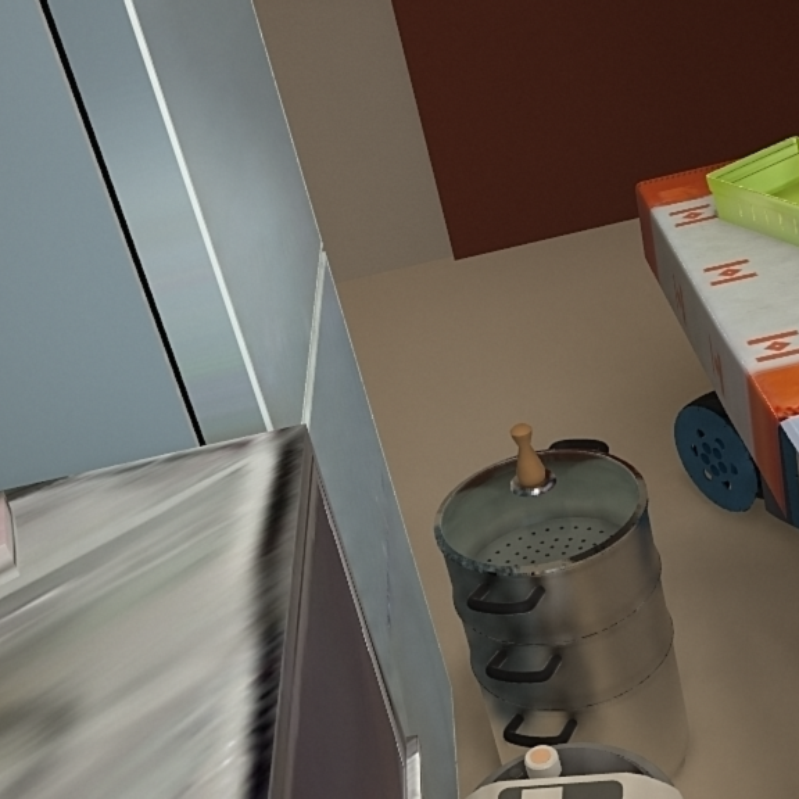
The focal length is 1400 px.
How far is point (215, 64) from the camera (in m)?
1.223
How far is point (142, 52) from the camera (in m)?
0.973
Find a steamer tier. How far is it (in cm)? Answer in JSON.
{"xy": [637, 647], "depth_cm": 165.1}
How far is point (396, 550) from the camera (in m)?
1.700
